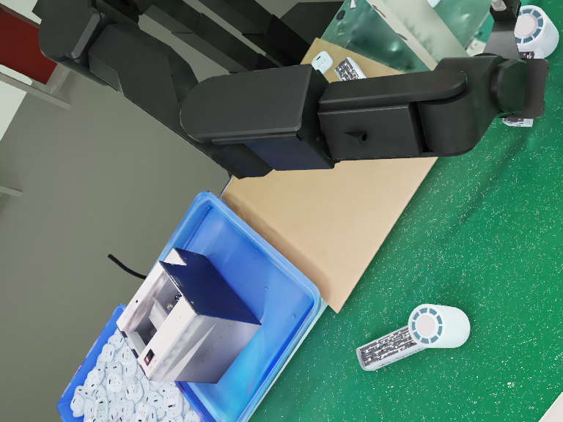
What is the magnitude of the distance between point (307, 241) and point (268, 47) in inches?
26.16

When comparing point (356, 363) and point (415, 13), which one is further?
point (356, 363)

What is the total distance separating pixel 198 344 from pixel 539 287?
0.460 metres

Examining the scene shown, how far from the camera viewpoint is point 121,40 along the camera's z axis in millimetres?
832

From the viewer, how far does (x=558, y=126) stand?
29.60 inches

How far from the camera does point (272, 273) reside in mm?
932

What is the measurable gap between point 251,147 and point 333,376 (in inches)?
14.85

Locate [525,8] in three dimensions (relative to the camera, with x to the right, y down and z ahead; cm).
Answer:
(30.1, -25.0, 73.7)

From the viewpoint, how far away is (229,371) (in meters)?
0.934

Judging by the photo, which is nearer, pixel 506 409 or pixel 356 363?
pixel 506 409

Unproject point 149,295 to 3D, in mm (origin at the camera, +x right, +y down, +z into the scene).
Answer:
(-197, 126, 890)

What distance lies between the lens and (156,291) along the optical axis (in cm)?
89.4

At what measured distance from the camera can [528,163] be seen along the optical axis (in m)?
0.763

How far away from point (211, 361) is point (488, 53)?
573 mm

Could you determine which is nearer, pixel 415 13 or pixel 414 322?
pixel 415 13

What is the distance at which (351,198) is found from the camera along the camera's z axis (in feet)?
2.894

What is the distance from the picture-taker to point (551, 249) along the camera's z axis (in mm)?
719
